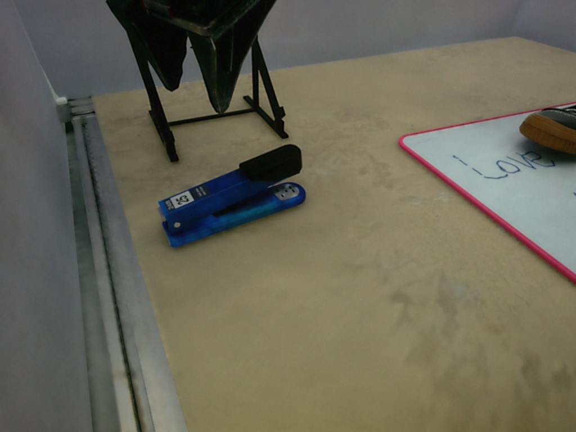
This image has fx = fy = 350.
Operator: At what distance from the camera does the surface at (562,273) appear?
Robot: about 0.311 m
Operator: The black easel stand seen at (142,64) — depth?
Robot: about 0.421 m
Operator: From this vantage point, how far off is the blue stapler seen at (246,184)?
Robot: about 0.323 m
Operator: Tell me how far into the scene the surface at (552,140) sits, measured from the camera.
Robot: about 0.421 m
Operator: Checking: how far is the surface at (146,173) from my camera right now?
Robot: about 0.407 m
